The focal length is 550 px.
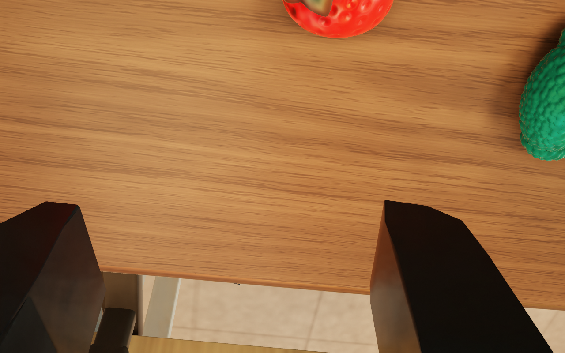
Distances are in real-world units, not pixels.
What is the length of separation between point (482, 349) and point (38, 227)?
2.62 inches

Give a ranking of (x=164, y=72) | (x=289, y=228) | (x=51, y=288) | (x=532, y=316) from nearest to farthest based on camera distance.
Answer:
(x=51, y=288), (x=164, y=72), (x=289, y=228), (x=532, y=316)

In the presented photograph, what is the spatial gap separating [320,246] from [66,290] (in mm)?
200

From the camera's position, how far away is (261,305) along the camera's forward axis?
1.371 meters

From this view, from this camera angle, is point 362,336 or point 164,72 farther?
point 362,336

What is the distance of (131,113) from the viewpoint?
232mm

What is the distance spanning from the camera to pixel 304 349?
1.479 meters

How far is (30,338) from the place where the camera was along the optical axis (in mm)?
75

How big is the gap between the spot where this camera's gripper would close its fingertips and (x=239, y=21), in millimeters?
129

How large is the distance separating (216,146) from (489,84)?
0.383 ft

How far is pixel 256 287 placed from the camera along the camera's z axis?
133.2 centimetres

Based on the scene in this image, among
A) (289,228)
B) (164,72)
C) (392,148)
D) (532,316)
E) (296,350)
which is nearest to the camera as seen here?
(164,72)

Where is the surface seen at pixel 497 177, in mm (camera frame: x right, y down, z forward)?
(98, 1, 253)

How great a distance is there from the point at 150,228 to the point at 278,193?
6.7 cm

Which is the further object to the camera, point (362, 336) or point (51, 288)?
point (362, 336)

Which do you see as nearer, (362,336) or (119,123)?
(119,123)

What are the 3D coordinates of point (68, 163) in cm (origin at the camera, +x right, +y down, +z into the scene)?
(-9.6, -0.6, 24.7)

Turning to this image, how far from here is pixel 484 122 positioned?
9.25 inches

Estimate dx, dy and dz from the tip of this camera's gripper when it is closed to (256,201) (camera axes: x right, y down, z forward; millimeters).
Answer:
(-4, -1, 160)

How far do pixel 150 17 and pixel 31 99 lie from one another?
64 millimetres

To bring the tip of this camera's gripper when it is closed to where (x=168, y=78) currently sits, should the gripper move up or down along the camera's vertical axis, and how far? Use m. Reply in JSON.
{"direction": "up", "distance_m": 0.052}

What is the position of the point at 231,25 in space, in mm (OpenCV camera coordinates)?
(-19, -57, 209)

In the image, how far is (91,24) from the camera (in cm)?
20.8

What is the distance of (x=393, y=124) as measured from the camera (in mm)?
235

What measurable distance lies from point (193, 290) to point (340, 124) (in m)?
1.166

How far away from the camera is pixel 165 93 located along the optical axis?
226 mm

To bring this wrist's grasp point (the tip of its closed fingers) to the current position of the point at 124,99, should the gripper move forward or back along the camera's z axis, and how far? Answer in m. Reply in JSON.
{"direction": "forward", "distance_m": 0.127}
